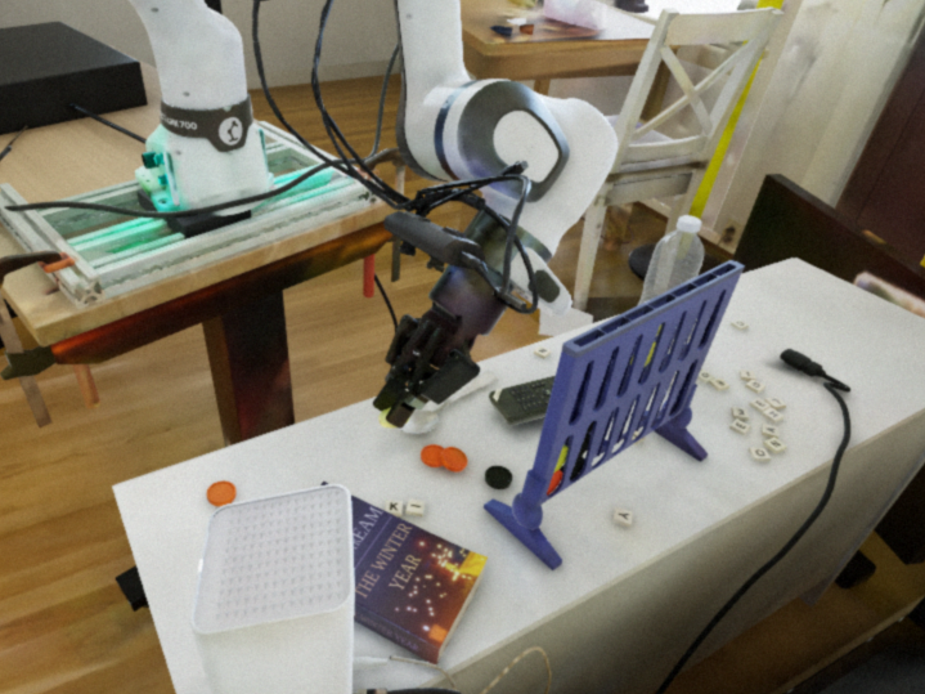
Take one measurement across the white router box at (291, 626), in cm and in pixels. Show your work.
Real span ~ 10.1 cm
Endpoints: (196, 647), (353, 613)
Apparent span = sqrt((353 - 196)**2 + (647 - 613)**2) = 161 px
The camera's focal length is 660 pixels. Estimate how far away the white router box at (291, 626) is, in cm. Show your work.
Depth = focal length * real span / apparent span = 660 * 10.1 / 161 = 41.4 cm
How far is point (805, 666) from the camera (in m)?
1.241
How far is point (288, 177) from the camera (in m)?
1.057
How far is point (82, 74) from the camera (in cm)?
130.2
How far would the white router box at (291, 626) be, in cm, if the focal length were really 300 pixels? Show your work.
Depth = focal length * real span / apparent span = 300 * 10.1 / 161 = 18.8 cm
